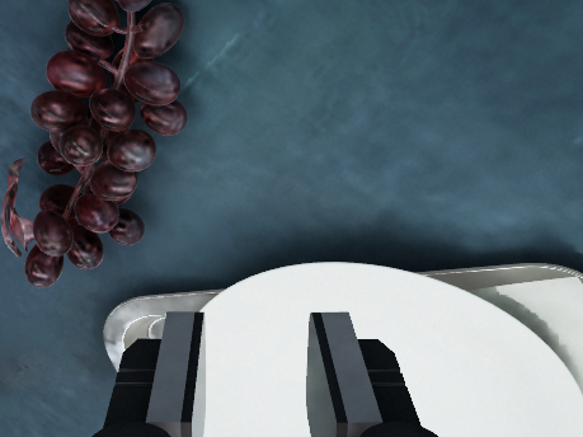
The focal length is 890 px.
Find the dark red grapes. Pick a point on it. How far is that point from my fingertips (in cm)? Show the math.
Where the fingertips would meet: at (257, 376), depth ≈ 15.9 cm
Dark red grapes: at (71, 71), depth ≈ 36.0 cm
Ahead = object depth - fingertip depth = 36.0 - 15.9 = 20.1 cm
Right of the fingertips ≈ -6.9 cm
Down from the fingertips ≈ -10.3 cm
Straight-line distance = √(ahead² + right² + down²) = √(20.1² + (-6.9)² + (-10.3)²) = 23.6 cm
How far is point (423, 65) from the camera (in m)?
0.348
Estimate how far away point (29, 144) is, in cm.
42.9
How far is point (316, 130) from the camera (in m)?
0.380
